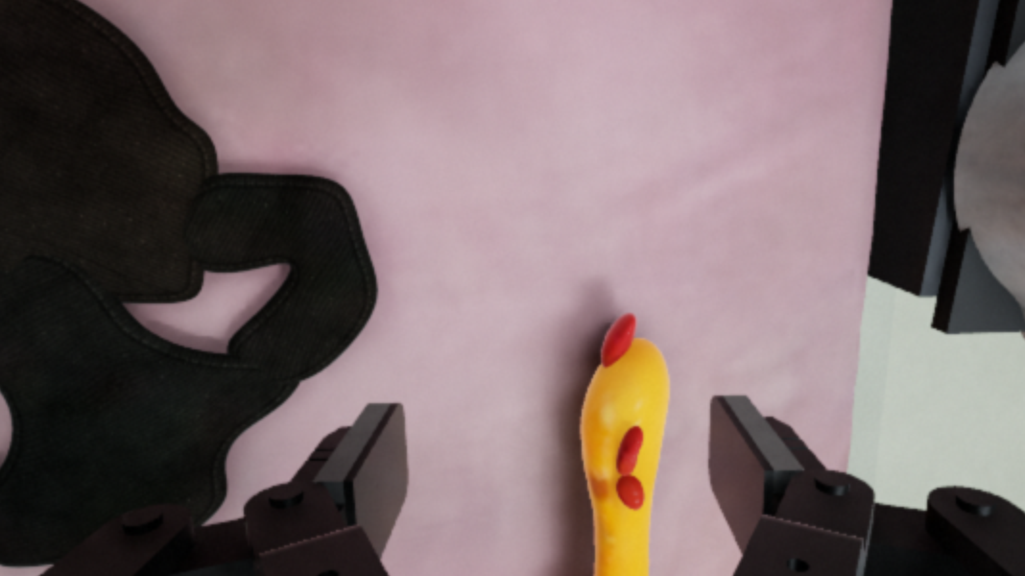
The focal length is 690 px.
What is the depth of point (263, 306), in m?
0.247
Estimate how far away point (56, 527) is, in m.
0.247
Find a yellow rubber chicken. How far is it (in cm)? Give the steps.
Position in the image: (617, 471)
Edge pixels: (581, 452), (657, 460)
Apparent span = sqrt((657 - 581)**2 + (460 - 452)**2) = 76 px
Real span ~ 3.0 cm
Distance from the camera = focal length * real span / apparent span = 690 * 3.0 / 76 = 27.2 cm
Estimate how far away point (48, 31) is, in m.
0.207
